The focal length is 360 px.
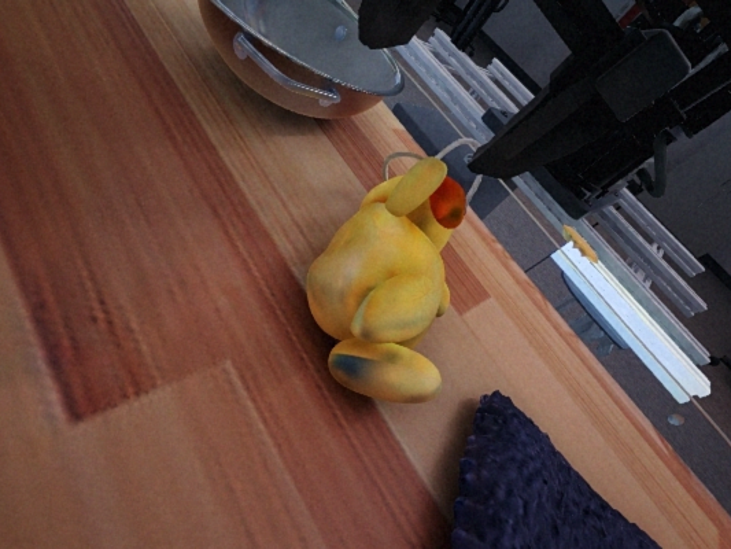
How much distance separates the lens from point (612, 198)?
398 millimetres

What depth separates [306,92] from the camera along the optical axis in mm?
114

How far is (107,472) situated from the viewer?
6.4 centimetres

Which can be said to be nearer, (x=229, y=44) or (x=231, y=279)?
(x=231, y=279)

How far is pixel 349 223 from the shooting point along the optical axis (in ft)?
0.35

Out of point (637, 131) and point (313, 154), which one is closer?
point (637, 131)

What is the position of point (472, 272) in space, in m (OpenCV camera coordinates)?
(0.050, -0.001, 0.169)

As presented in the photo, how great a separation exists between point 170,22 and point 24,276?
0.14 meters

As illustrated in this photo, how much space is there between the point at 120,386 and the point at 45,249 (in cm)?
3.5

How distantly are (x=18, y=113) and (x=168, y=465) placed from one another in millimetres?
97

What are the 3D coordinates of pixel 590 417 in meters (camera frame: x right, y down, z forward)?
(0.095, 0.060, 0.150)

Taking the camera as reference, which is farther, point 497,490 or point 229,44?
point 229,44

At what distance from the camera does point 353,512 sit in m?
0.08

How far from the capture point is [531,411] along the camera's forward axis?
13.3cm

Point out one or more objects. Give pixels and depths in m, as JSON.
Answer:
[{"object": "yellow plush toy", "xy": [380, 249], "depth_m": 0.093}]

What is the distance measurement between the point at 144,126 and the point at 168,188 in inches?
1.04

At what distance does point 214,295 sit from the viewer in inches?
3.70

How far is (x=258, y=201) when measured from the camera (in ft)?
0.40
